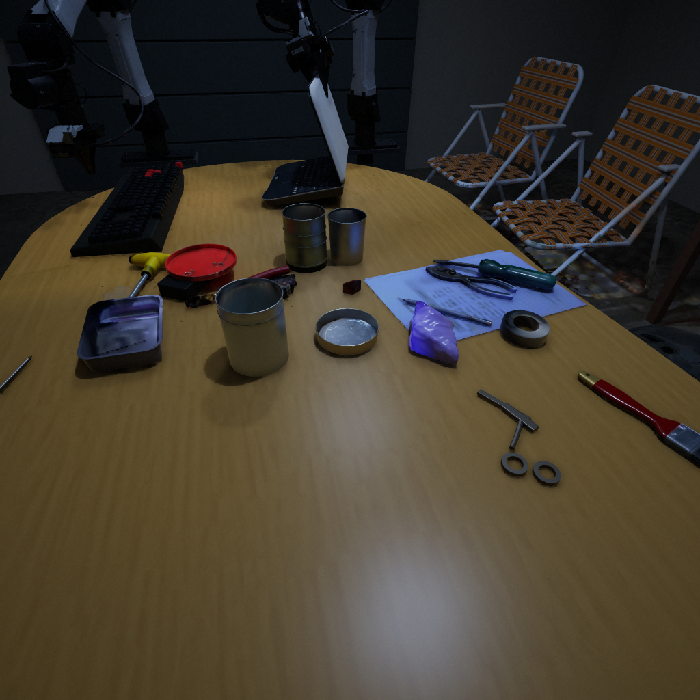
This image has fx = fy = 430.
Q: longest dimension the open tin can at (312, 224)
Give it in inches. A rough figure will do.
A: 5 in.
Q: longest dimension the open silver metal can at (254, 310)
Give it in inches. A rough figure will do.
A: 5 in.
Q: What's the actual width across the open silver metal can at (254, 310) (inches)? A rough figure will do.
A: 3 in.
